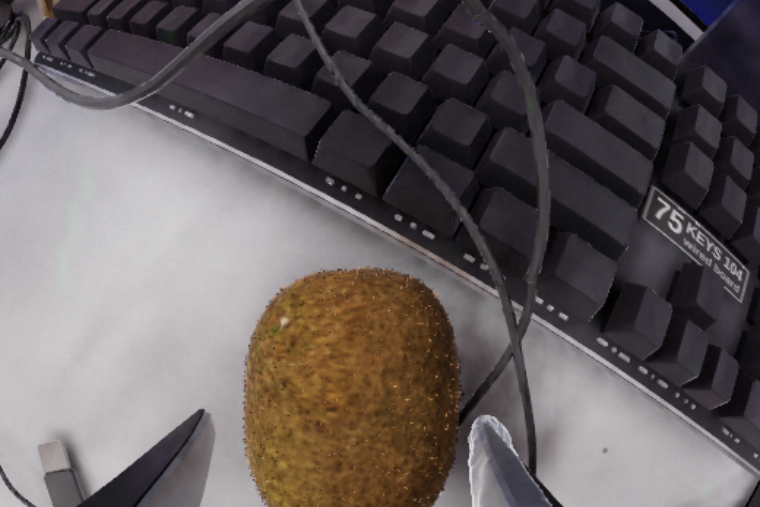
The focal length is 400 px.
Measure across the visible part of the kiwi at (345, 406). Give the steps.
Physical size ≈ 4.9 cm
Edges: (244, 406), (458, 406)
Size in the image = 458 - 244 = 214 px
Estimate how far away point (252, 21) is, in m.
0.11
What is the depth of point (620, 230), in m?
0.09
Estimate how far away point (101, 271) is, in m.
0.14
